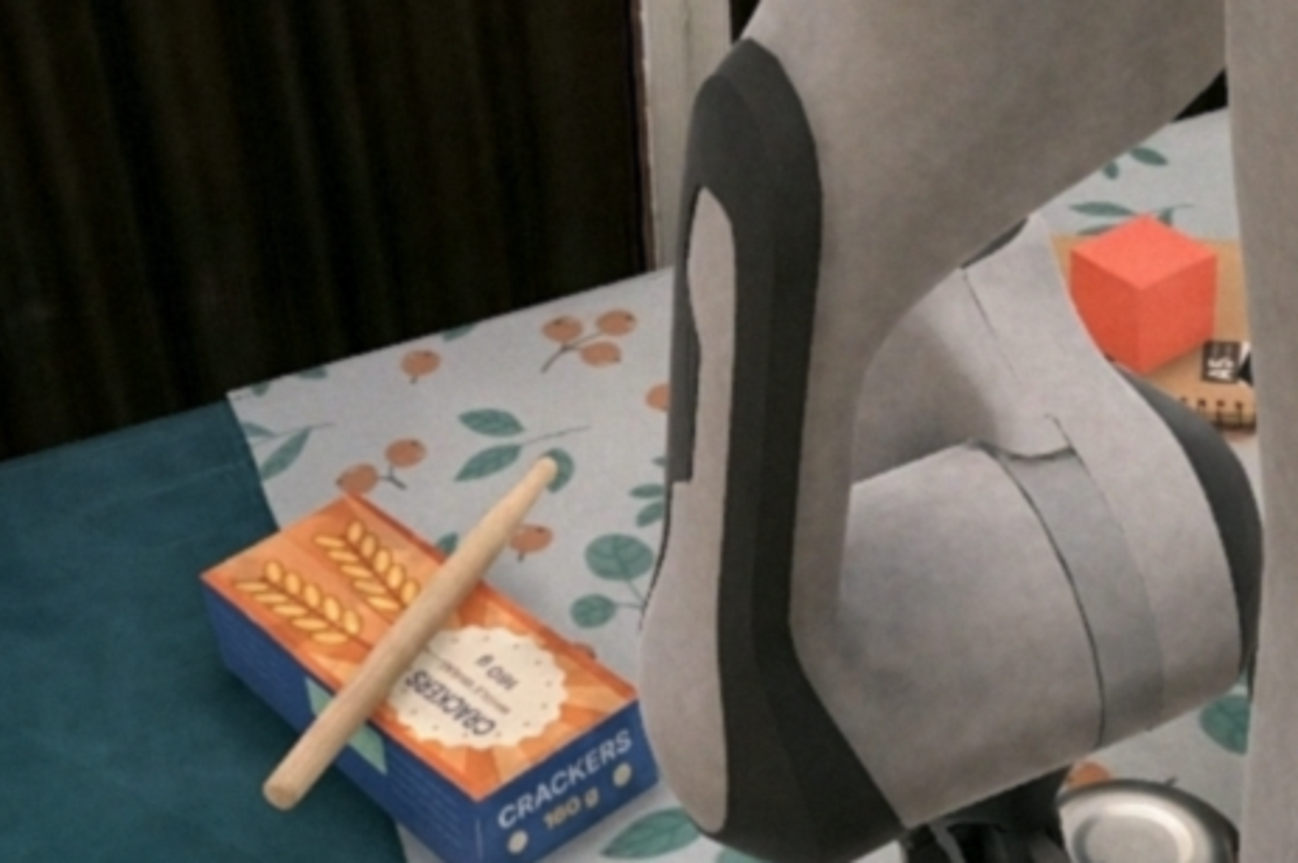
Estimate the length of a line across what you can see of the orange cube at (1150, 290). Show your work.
Real size: about 6.8 cm
Edges: (1118, 227), (1181, 352)
Apparent size = sqrt((1181 - 1118)^2 + (352 - 227)^2) = 140 px
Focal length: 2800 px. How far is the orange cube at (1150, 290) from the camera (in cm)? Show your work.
Depth = focal length * real size / apparent size = 2800 * 6.8 / 140 = 136.0 cm
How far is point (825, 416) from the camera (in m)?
0.687
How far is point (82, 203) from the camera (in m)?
1.654
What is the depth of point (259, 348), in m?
1.707
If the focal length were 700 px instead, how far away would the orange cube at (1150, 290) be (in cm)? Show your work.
Depth = focal length * real size / apparent size = 700 * 6.8 / 140 = 34.0 cm
